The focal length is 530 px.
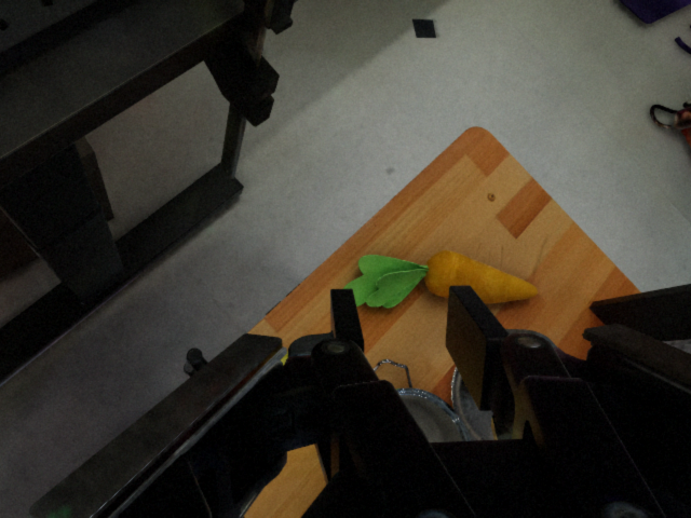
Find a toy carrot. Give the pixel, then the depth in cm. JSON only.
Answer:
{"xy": [442, 274], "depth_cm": 42.2}

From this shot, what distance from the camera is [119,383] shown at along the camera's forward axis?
875 mm

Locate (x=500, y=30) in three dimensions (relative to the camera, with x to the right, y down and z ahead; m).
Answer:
(0.397, -0.587, 1.368)

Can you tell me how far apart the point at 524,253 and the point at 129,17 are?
37.5 centimetres

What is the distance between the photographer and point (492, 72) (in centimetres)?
132.1

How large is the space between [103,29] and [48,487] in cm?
78.5

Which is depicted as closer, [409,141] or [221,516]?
[221,516]

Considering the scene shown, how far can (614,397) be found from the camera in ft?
0.385

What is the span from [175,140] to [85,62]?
78.1 cm

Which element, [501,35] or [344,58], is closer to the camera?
[344,58]

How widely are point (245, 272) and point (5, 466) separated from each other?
49.0 cm

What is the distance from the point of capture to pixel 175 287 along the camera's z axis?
37.22 inches

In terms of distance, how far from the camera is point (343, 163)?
112.2cm

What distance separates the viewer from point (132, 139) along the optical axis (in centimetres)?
99.4

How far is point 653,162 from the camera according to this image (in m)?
1.407

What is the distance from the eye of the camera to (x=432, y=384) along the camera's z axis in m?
0.432

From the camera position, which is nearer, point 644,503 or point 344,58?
point 644,503

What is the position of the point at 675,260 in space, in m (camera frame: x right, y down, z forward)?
(0.818, 0.004, 1.337)
